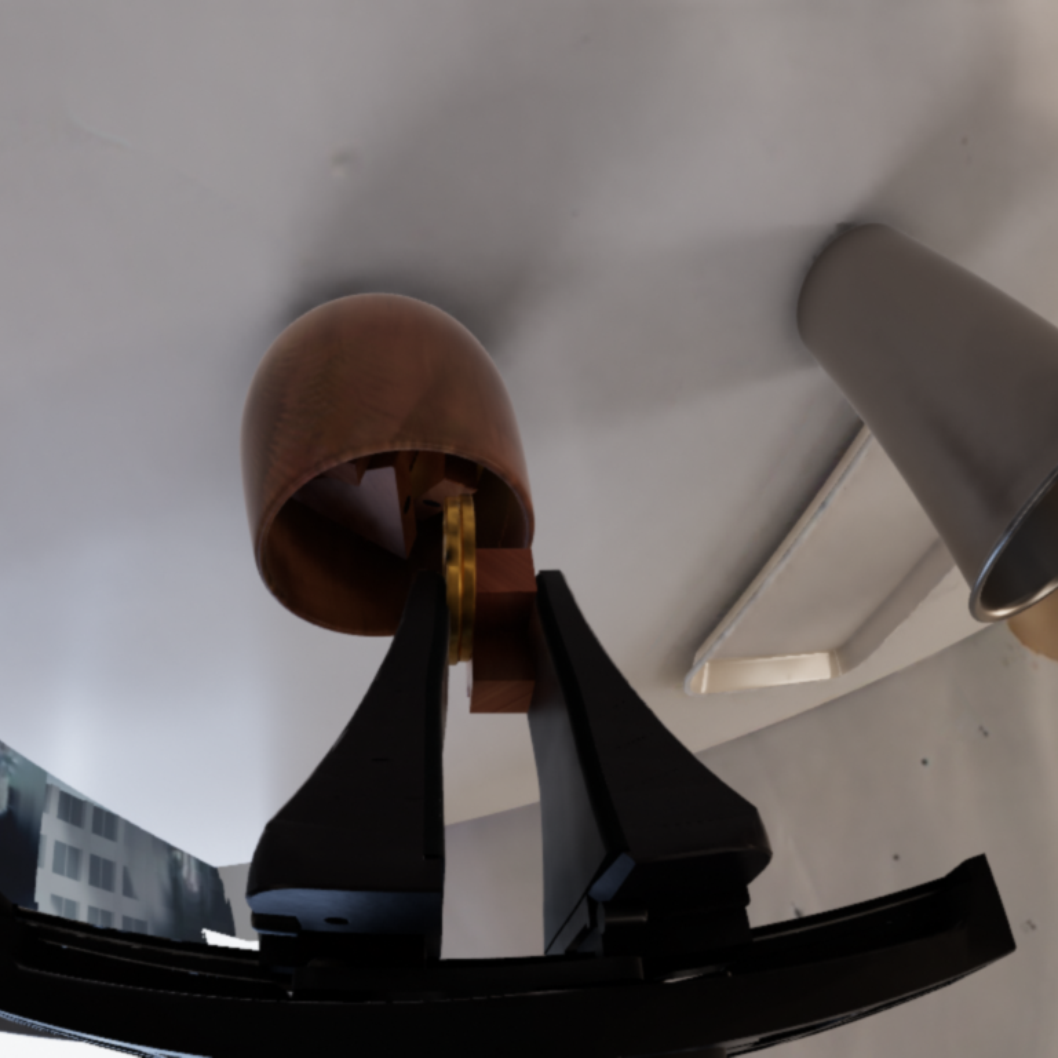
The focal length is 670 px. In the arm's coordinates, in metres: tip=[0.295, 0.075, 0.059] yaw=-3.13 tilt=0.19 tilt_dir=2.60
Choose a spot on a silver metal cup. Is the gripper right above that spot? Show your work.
Silver metal cup: pixel (991, 448)
Where the gripper would land: (469, 551)
Error right in the image: about 0.132 m
Error up in the image: about 0.034 m
Image right, in the arm's axes = (cos(yaw), sin(yaw)) = (cos(-3.13), sin(-3.13)) = (-1.000, -0.012)
Image up, in the arm's axes = (-sin(yaw), cos(yaw)) = (0.012, -1.000)
Move = error right * image right + error up * image up = 0.132 * (-1.000, -0.012) + 0.034 * (0.012, -1.000) = (-0.132, -0.036) m
Target = tip + move = (0.295, 0.075) + (-0.132, -0.036) = (0.163, 0.039) m
Length of the move = sqrt((-0.132)^2 + (-0.036)^2) = 0.137 m
Lined up (within 0.02 m)? 0.137 >= 0.02, so no
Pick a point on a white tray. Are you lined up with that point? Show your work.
White tray: pixel (836, 559)
Where the gripper would land: (469, 551)
Error right in the image: about 0.240 m
Error up in the image: about -0.140 m
Image right, in the arm's axes = (cos(yaw), sin(yaw)) = (cos(-3.13), sin(-3.13)) = (-1.000, -0.012)
Image up, in the arm's axes = (-sin(yaw), cos(yaw)) = (0.012, -1.000)
Move = error right * image right + error up * image up = 0.240 * (-1.000, -0.012) + (-0.140) * (0.012, -1.000) = (-0.242, 0.137) m
Target = tip + move = (0.295, 0.075) + (-0.242, 0.137) = (0.053, 0.212) m
Length of the move = sqrt((-0.242)^2 + 0.137^2) = 0.278 m
Lined up (within 0.02 m)? 0.278 >= 0.02, so no
